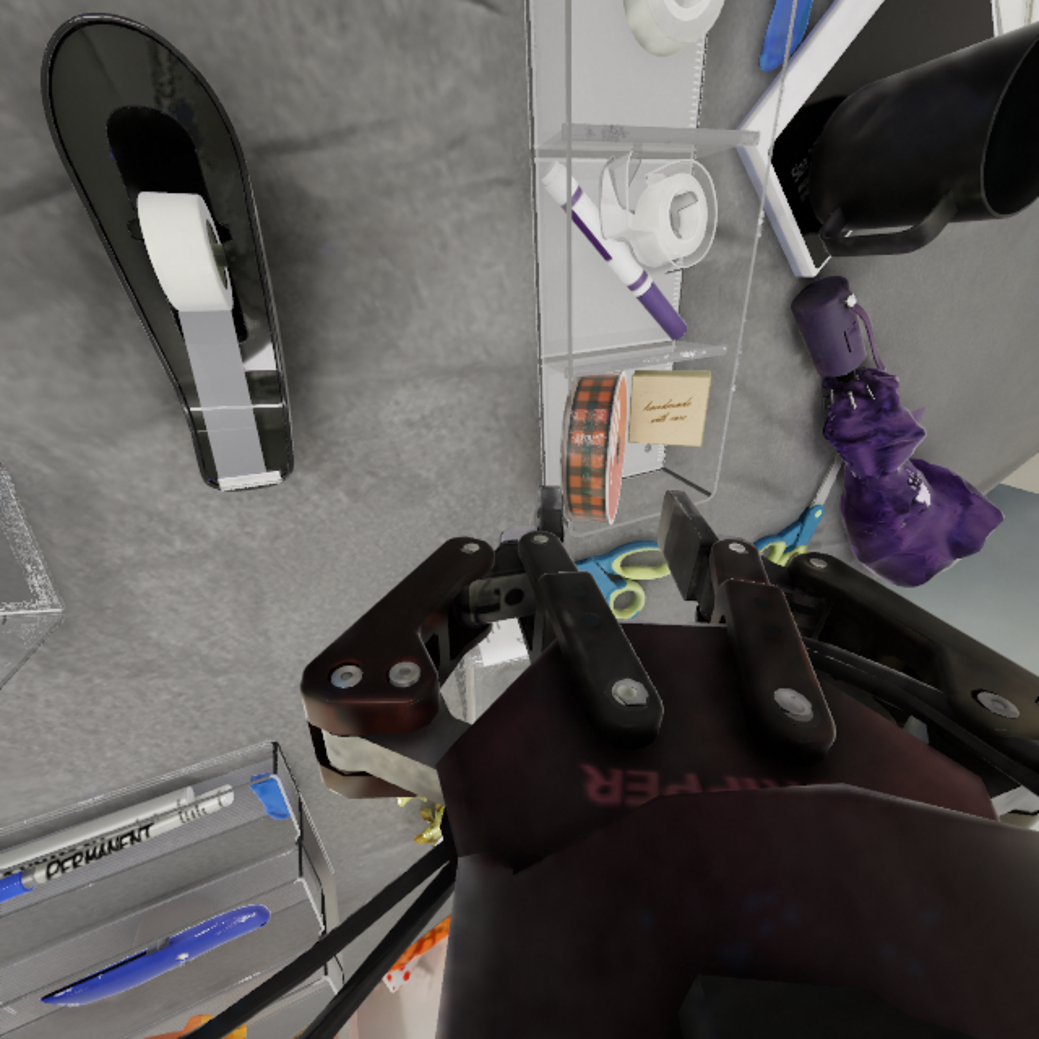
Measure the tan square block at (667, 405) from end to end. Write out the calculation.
Real span ≈ 5.3 cm
Edges: (630, 404), (707, 408)
Span in pixels = √((707 - 630)² + (408 - 404)²) = 77 px
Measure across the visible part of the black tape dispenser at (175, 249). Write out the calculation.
Real span ≈ 5.8 cm
Edges: (118, 275), (257, 213)
Span in pixels = √((257 - 118)² + (275 - 213)²) = 152 px
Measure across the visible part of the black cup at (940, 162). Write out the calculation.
Real span ≈ 9.0 cm
Edges: (908, 70), (961, 222)
Span in pixels = √((961 - 908)² + (222 - 70)²) = 161 px
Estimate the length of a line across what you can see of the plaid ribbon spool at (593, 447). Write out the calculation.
Real span ≈ 8.8 cm
Edges: (593, 375), (593, 521)
Span in pixels = 521 - 375 = 146 px
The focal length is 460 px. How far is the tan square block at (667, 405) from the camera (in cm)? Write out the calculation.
Distance = focal length × real span / span in pixels = 460 × 5.3 / 77 = 31.7 cm
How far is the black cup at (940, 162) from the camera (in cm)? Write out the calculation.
Distance = focal length × real span / span in pixels = 460 × 9.0 / 161 = 25.7 cm
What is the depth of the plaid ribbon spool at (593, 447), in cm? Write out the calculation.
Distance = focal length × real span / span in pixels = 460 × 8.8 / 146 = 27.7 cm
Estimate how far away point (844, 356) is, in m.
0.377
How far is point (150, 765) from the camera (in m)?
0.330
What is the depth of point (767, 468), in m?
0.451
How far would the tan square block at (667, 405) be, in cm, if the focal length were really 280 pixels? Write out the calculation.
Distance = focal length × real span / span in pixels = 280 × 5.3 / 77 = 19.3 cm
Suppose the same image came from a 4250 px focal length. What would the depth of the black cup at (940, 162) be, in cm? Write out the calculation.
Distance = focal length × real span / span in pixels = 4250 × 9.0 / 161 = 237.6 cm
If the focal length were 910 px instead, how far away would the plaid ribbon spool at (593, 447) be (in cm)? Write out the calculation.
Distance = focal length × real span / span in pixels = 910 × 8.8 / 146 = 54.8 cm
